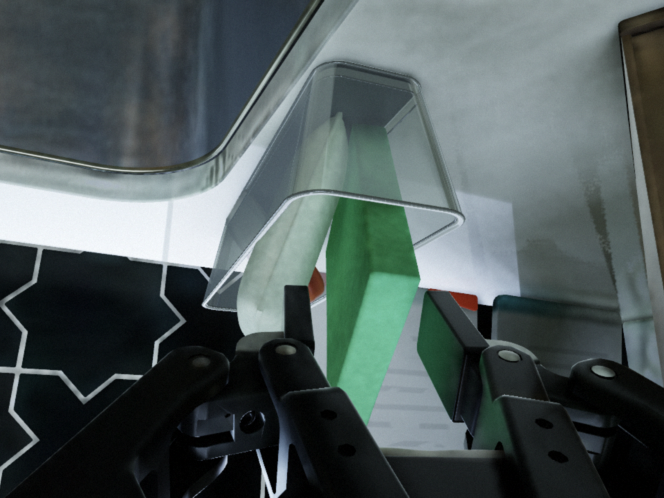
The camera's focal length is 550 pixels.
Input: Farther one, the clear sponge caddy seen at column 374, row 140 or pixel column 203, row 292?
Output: pixel column 203, row 292
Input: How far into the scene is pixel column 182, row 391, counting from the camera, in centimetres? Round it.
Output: 10cm
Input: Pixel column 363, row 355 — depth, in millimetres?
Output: 188mm
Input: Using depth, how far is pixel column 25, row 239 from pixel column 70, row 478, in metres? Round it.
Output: 0.43m
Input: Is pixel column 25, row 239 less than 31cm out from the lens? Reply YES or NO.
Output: NO
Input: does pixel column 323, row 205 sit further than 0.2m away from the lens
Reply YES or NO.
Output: YES
